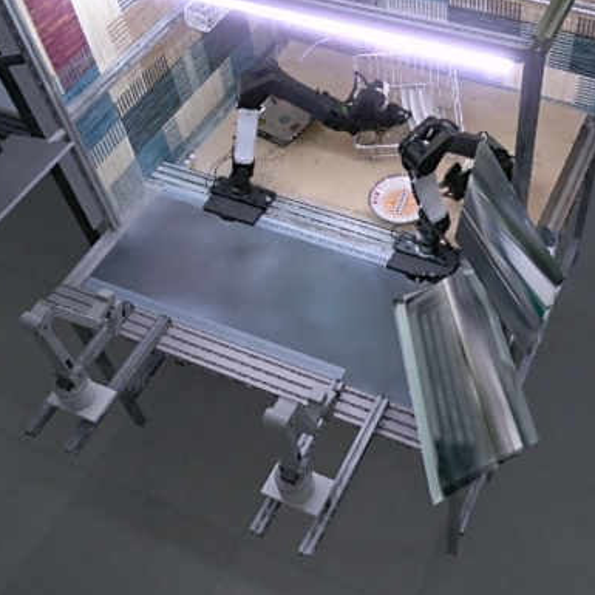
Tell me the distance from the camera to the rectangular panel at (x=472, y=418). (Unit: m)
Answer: 1.49
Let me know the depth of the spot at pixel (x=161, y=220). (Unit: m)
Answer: 2.44
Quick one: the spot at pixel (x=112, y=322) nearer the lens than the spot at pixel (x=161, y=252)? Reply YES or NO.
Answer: YES
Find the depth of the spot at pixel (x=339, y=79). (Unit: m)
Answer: 2.74
